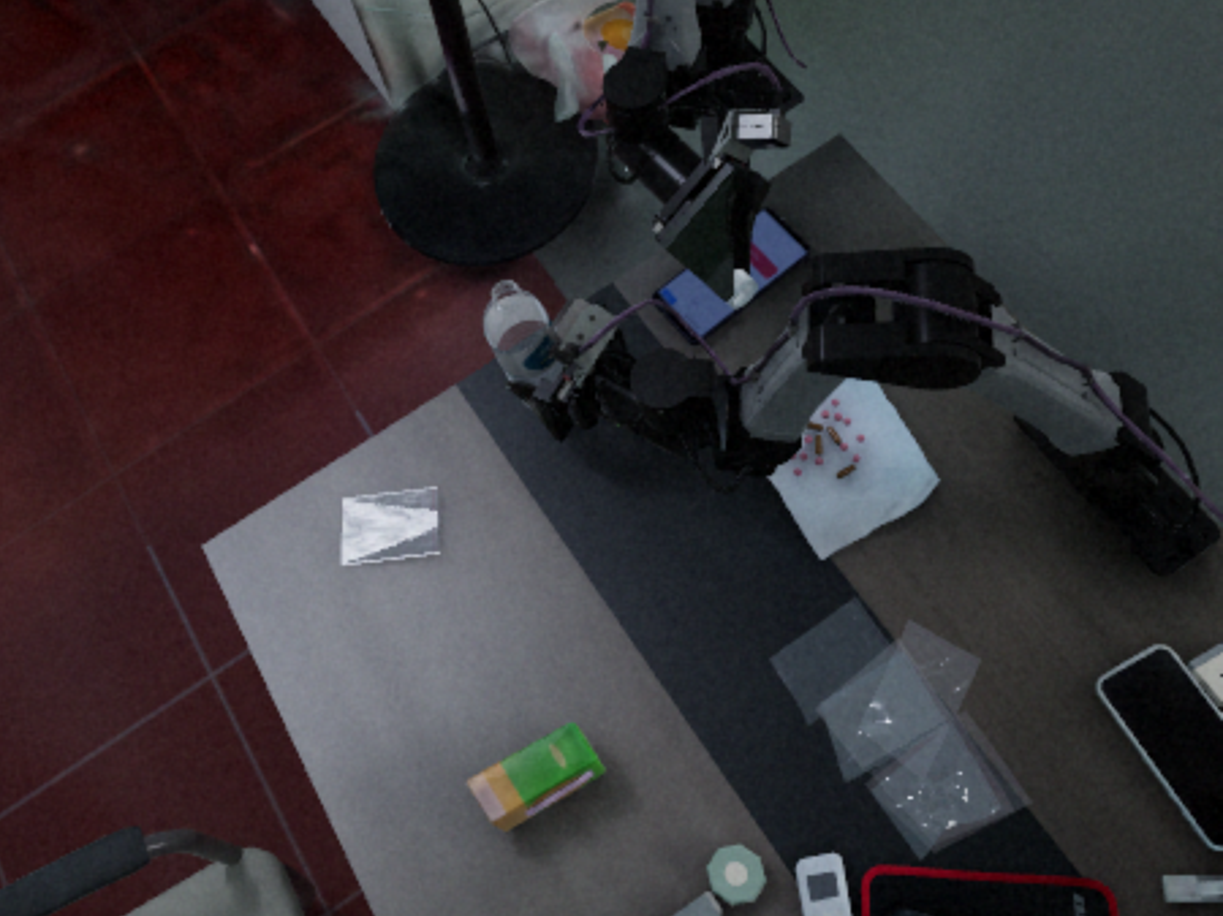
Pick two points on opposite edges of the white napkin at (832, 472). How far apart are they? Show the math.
True size ≈ 14.1 cm
Edge pixels: (785, 502), (907, 427)
Size in pixels = sqrt((907 - 785)^2 + (502 - 427)^2) = 143 px
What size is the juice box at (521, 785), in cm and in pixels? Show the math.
True size ≈ 10.6 cm
Edge pixels: (481, 808), (589, 747)
Size in pixels = sqrt((589 - 481)^2 + (808 - 747)^2) = 124 px
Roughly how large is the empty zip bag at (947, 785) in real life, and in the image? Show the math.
True size ≈ 8.7 cm
Edge pixels: (894, 821), (978, 765)
Size in pixels = sqrt((978 - 894)^2 + (821 - 765)^2) = 101 px
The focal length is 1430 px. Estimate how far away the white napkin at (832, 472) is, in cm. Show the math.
Depth = focal length * true size / size in pixels = 1430 * 14.1 / 143 = 141.0 cm
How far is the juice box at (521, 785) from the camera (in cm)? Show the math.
Depth = focal length * true size / size in pixels = 1430 * 10.6 / 124 = 122.2 cm
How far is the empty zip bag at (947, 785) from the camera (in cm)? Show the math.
Depth = focal length * true size / size in pixels = 1430 * 8.7 / 101 = 123.2 cm
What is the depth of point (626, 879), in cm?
124.6
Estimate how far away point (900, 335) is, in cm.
104.9
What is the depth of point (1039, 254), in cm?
228.8
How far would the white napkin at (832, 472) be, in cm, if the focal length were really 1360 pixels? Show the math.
Depth = focal length * true size / size in pixels = 1360 * 14.1 / 143 = 134.1 cm
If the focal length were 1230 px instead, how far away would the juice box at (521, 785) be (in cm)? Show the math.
Depth = focal length * true size / size in pixels = 1230 * 10.6 / 124 = 105.1 cm
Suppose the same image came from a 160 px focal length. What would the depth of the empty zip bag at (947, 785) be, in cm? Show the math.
Depth = focal length * true size / size in pixels = 160 * 8.7 / 101 = 13.8 cm
